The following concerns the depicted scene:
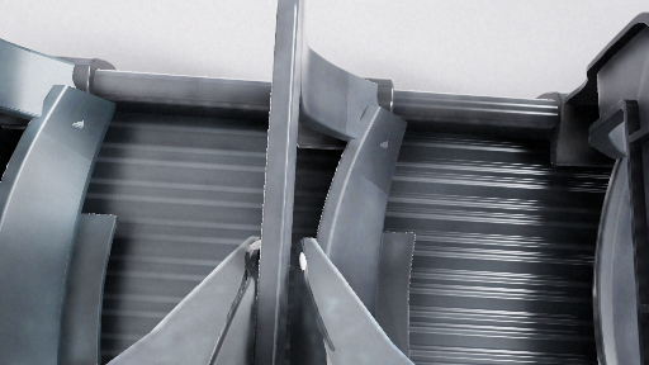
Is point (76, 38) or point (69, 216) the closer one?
point (69, 216)

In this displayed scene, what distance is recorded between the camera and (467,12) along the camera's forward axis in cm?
21.4

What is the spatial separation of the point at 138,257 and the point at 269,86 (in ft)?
0.179

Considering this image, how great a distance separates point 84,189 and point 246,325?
82 millimetres

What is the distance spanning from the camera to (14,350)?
0.515 feet

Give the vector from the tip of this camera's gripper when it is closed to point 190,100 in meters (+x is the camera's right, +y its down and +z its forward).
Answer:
(-0.024, -0.036, 0.044)

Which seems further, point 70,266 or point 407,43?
point 407,43

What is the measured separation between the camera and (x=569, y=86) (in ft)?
0.695

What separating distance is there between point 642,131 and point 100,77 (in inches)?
4.81

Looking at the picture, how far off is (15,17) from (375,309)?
0.131 meters

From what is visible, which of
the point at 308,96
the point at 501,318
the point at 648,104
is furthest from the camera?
the point at 501,318

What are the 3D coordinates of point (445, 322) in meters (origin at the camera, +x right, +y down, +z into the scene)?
(0.031, 0.036, 0.180)

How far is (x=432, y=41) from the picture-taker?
0.693 ft

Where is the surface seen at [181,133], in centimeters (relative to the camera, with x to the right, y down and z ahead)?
(-3.8, -1.3, 18.7)

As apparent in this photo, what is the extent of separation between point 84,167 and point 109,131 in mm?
18

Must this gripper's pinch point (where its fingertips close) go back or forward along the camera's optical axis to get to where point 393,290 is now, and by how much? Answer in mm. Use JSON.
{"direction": "forward", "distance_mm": 42}

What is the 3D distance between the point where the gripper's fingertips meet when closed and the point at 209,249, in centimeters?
5.4

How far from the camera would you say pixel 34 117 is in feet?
0.535

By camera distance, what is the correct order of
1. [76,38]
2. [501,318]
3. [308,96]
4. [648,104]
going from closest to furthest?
[648,104] → [308,96] → [501,318] → [76,38]

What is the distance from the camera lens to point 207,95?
17.5cm

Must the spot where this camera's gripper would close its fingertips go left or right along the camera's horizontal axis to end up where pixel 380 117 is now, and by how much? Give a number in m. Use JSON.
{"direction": "right", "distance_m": 0.022}

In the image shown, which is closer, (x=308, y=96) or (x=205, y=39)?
(x=308, y=96)

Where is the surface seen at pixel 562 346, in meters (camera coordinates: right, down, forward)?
(0.061, 0.042, 0.181)

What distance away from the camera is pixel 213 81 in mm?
175

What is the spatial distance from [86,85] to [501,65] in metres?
0.118

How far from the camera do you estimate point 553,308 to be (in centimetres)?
18.3

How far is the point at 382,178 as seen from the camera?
0.571 feet
